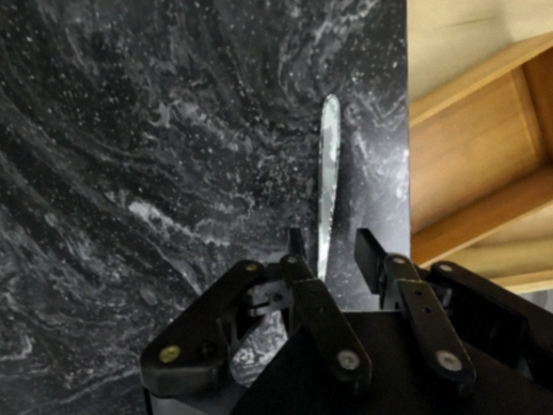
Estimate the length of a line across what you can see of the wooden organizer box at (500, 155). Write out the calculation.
Real span ~ 16.2 cm
Edges: (460, 73), (529, 214)
Span in pixels = sqrt((529 - 460)**2 + (214 - 73)**2) = 157 px
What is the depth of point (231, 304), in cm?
9.5
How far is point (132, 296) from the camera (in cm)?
19.3
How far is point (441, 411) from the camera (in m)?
0.062
